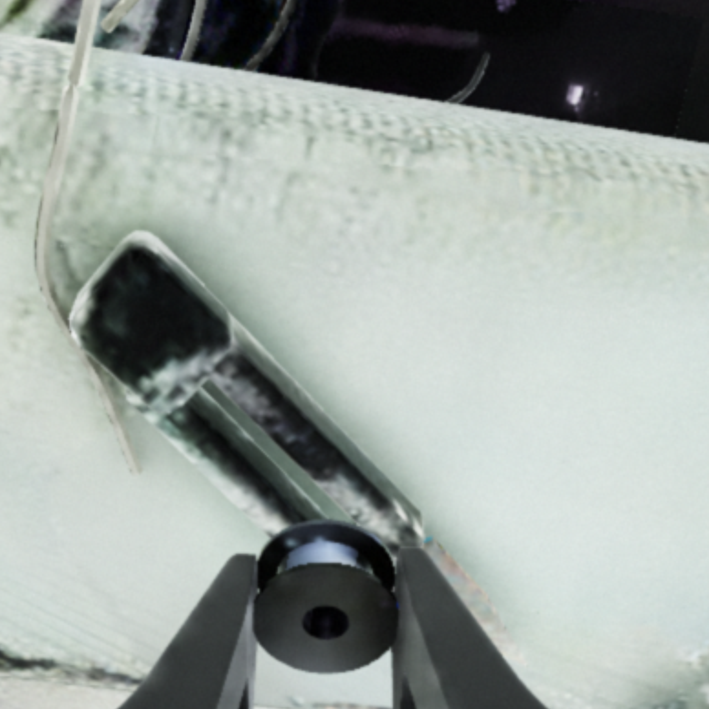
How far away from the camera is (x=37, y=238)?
0.423 ft

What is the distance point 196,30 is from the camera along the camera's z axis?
1.056 ft

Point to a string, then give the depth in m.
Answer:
(114, 19), 0.154 m

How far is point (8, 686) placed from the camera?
0.592 ft

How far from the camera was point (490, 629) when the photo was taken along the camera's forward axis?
16.6cm

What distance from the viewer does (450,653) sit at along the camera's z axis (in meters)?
0.082

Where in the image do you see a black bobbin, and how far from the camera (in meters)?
[315,624], 0.110 meters

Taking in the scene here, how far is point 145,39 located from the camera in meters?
0.325

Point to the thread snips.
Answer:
(117, 318)

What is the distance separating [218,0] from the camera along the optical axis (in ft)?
1.164
